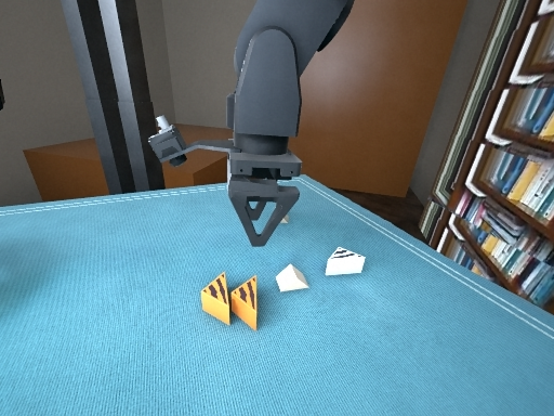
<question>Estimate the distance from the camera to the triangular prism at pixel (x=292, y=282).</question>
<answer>Approximately 31.5 cm</answer>
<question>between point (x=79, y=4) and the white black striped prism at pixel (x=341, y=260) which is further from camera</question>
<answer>Point (x=79, y=4)</answer>
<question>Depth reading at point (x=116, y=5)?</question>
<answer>Approximately 52.7 cm</answer>
